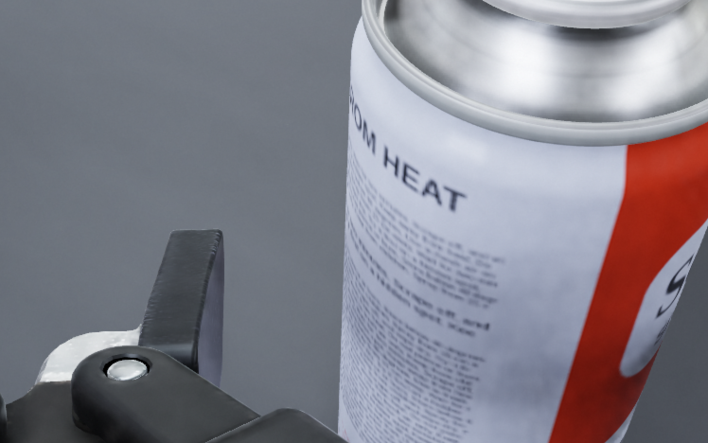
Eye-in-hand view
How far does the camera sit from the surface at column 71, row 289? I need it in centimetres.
28.1 cm
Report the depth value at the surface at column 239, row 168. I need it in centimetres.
31.7 cm
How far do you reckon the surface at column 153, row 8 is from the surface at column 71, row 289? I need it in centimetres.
13.3 cm
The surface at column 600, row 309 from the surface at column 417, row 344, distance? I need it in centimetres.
2.7 cm
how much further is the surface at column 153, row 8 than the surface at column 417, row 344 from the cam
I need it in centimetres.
22.4 cm
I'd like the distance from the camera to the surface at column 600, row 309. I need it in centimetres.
13.7 cm
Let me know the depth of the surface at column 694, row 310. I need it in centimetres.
28.3 cm
